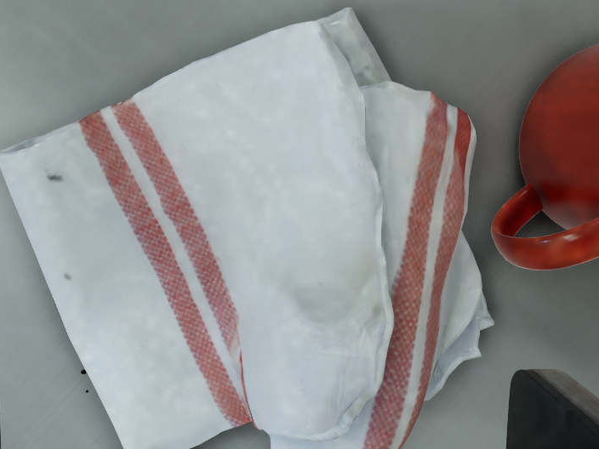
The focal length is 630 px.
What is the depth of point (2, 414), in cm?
26.8
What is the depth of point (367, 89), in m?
0.220
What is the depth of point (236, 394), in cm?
25.2
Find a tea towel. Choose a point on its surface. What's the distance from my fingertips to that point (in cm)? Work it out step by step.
Where the fingertips would meet: at (249, 385), depth ~ 11.8 cm
Tea towel: at (288, 272), depth ~ 22.1 cm
Ahead = object depth - fingertip depth = 22.1 - 11.8 = 10.3 cm
Right of the fingertips ~ 1.9 cm
Down from the fingertips ~ -0.6 cm
Straight-line distance = sqrt(ahead**2 + right**2 + down**2) = sqrt(10.3**2 + 1.9**2 + (-0.6)**2) = 10.5 cm
